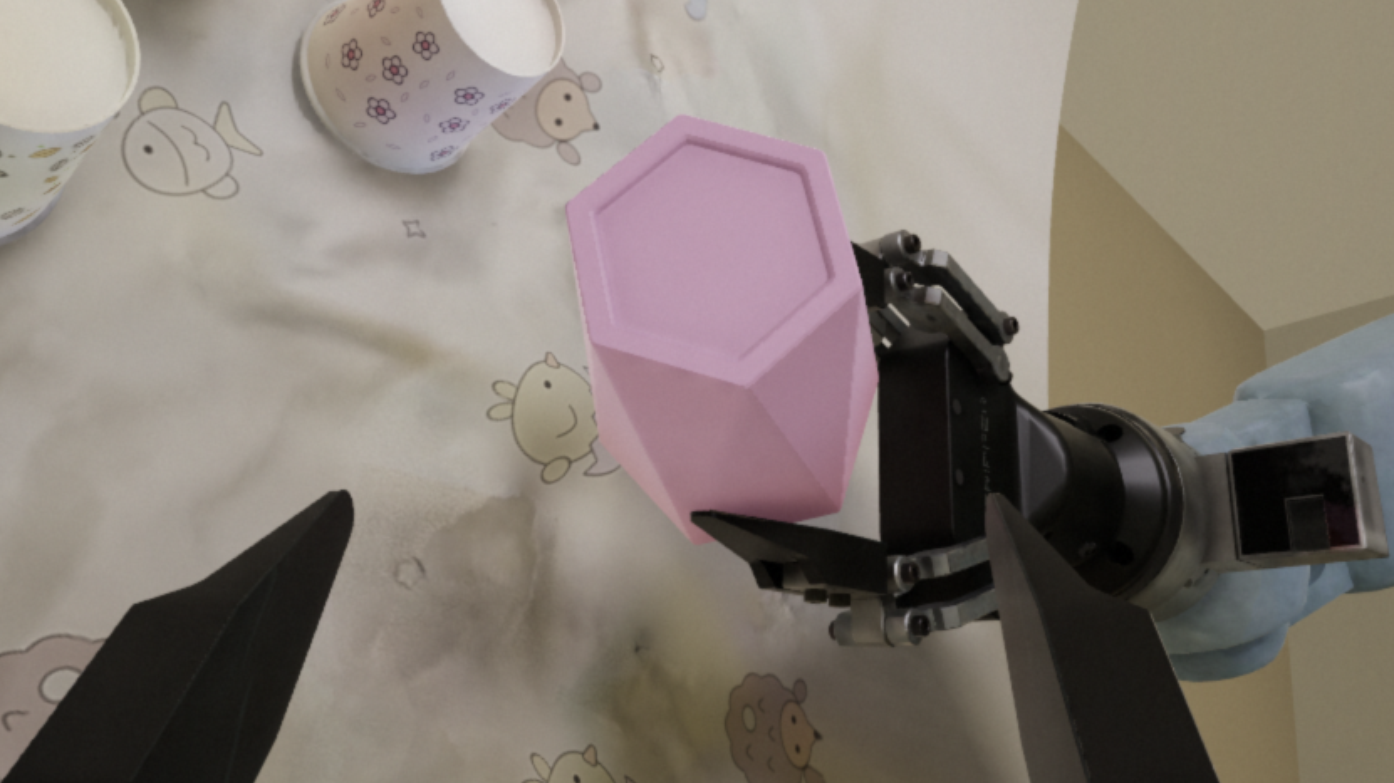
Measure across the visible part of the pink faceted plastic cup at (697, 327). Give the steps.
True size ≈ 4.8 cm
Endpoints: (585, 348), (865, 298)
Size in the image = sqrt((865 - 585)^2 + (348 - 298)^2) = 284 px
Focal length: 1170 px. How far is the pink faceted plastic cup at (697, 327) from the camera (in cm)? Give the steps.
Distance from the camera = focal length * true size / size in the image = 1170 * 4.8 / 284 = 19.8 cm
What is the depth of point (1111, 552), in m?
0.385
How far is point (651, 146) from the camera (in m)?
0.210
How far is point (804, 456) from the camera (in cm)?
23.8
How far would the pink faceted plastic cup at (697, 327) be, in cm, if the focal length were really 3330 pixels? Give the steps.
Distance from the camera = focal length * true size / size in the image = 3330 * 4.8 / 284 = 56.3 cm
